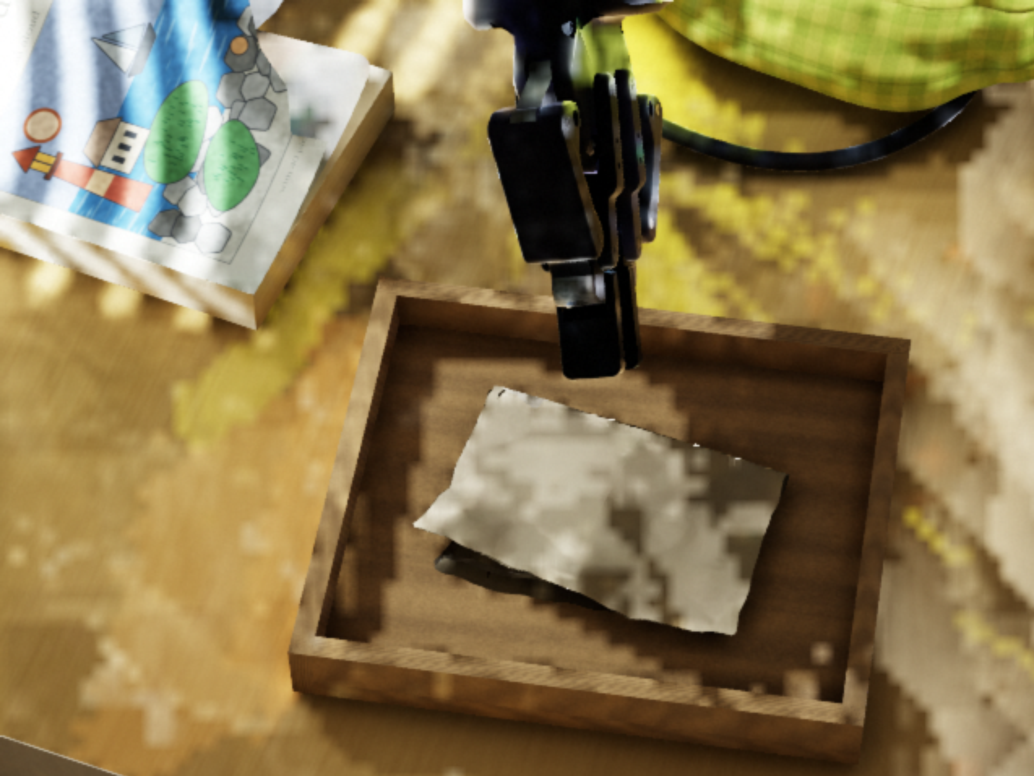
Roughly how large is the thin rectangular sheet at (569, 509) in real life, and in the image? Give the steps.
Physical size ≈ 11.6 cm
Edge pixels: (452, 475), (754, 564)
Size in the image = √((754 − 452)² + (564 − 475)²) = 315 px
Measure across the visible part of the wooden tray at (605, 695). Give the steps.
Physical size ≈ 19.2 cm
Edge pixels: (310, 658), (863, 729)
Size in the image = √((863 − 310)² + (729 − 658)²) = 558 px
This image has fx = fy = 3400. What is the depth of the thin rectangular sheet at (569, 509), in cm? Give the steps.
Distance = focal length × physical size / size in the image = 3400 × 11.6 / 315 = 125.2 cm
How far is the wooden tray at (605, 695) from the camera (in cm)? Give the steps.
Distance = focal length × physical size / size in the image = 3400 × 19.2 / 558 = 117.0 cm
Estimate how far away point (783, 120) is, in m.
1.356
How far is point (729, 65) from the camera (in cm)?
137.4
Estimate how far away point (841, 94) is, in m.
1.346
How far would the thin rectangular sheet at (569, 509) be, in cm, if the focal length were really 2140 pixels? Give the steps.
Distance = focal length × physical size / size in the image = 2140 × 11.6 / 315 = 78.8 cm
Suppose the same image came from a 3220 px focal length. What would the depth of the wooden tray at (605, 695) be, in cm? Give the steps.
Distance = focal length × physical size / size in the image = 3220 × 19.2 / 558 = 110.8 cm
